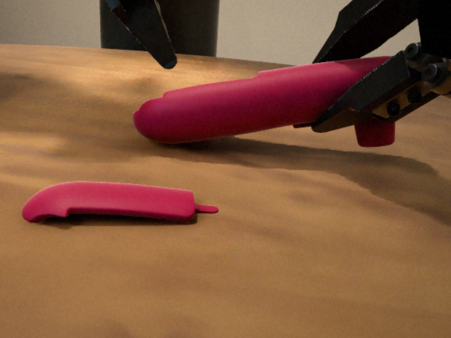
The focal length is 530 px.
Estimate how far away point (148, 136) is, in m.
0.253
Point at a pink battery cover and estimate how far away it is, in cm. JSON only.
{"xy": [56, 205], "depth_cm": 18.2}
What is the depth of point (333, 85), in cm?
23.3
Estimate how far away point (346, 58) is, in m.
0.246
